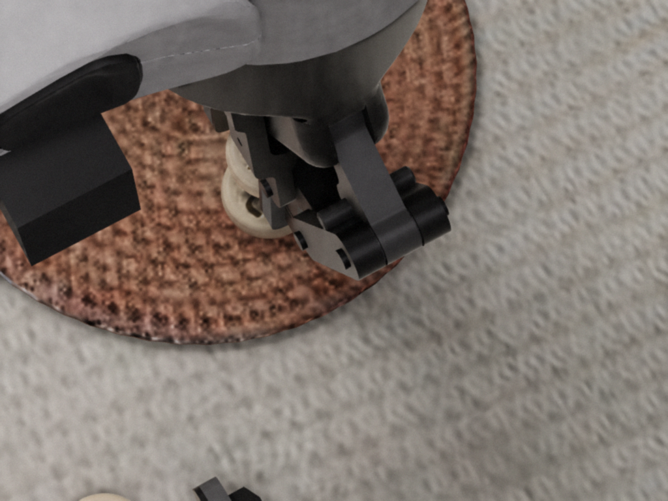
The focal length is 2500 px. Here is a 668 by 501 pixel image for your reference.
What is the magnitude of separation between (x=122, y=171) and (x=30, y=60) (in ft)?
0.11

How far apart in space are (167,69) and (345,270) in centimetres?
11.1

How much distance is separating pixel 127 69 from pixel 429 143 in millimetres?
244

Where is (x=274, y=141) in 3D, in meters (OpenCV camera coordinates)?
(-0.014, -0.026, 0.599)

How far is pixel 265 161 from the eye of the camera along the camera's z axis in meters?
0.60

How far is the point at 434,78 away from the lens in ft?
2.33

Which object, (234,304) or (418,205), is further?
(234,304)

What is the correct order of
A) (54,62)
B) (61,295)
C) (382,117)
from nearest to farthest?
(54,62)
(382,117)
(61,295)

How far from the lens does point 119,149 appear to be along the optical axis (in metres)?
0.49

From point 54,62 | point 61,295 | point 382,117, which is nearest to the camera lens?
point 54,62

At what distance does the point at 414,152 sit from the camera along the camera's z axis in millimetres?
702

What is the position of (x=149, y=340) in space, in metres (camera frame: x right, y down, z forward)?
(-0.050, 0.025, 0.686)

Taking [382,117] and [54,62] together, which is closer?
[54,62]

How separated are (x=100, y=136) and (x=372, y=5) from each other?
59 mm

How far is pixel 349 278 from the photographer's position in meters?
0.69

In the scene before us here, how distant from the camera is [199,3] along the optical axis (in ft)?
1.50

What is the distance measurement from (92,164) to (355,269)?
0.309 ft

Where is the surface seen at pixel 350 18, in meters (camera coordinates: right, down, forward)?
(0.003, -0.044, 0.479)

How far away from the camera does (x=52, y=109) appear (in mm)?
475

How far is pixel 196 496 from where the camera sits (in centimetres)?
63.8

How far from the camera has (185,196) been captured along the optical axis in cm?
69.7

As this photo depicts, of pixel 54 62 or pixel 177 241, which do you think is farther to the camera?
pixel 177 241

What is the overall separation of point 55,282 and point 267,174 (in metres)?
0.11
